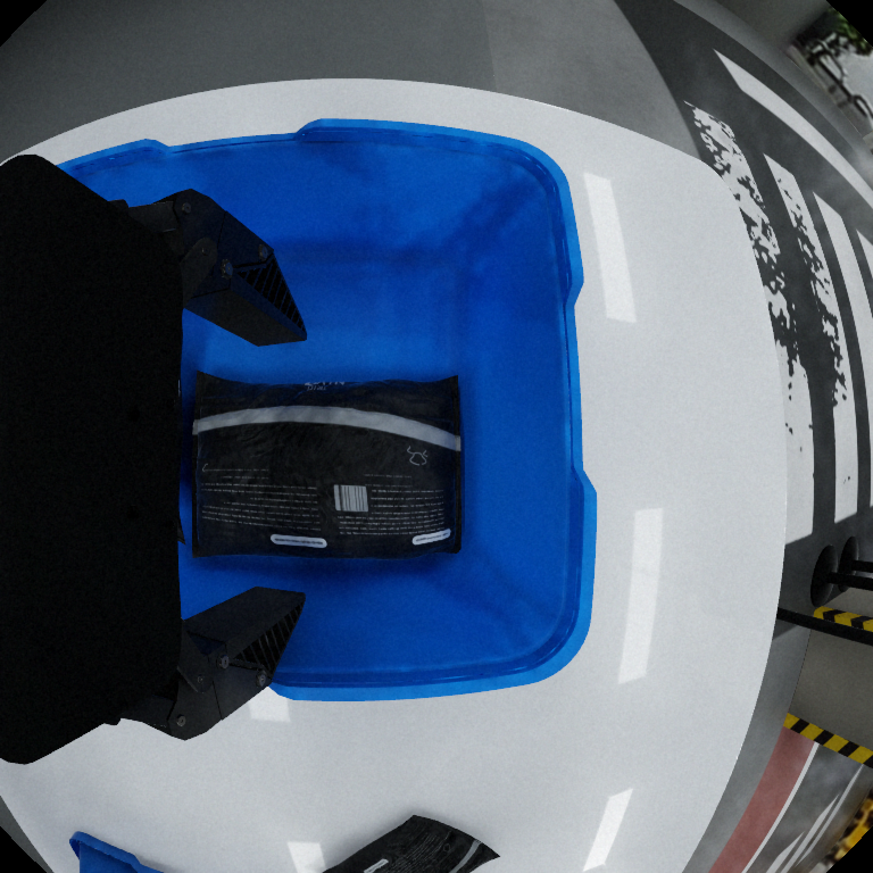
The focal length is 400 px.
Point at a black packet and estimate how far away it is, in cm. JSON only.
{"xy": [279, 463], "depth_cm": 15.8}
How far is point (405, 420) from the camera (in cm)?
17.8
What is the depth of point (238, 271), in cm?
10.2
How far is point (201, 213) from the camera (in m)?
0.082
